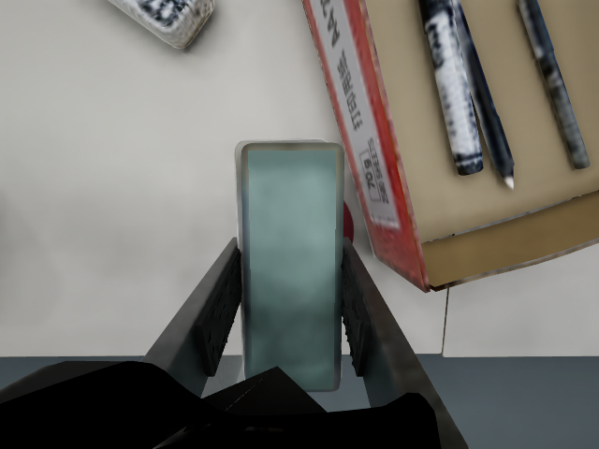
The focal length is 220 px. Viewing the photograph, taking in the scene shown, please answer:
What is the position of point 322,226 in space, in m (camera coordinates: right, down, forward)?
(0.009, 0.001, 0.087)

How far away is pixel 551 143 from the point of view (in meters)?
0.174

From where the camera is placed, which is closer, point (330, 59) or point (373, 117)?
point (373, 117)

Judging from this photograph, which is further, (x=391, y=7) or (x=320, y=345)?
(x=391, y=7)

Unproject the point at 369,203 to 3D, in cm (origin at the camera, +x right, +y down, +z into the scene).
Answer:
(5.2, -1.6, 16.4)

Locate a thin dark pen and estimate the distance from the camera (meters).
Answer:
[545, 44], 0.157 meters

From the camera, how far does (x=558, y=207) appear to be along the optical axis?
17.7cm

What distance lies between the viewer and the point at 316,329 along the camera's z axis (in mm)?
91

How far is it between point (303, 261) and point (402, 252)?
0.078 meters

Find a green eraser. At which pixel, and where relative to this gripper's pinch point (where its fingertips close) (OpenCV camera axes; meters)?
(293, 216), offset (0.002, -0.020, -0.025)

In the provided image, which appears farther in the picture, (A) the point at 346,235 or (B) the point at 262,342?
(A) the point at 346,235

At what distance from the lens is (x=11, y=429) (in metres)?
0.013

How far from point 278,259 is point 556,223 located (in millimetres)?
194

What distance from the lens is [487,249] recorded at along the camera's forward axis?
0.147 m

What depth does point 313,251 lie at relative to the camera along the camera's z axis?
0.088m

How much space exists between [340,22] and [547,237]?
17.9cm

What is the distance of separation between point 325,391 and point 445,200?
6.50 inches

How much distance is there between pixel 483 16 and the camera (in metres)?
0.162

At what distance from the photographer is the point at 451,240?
17.7cm
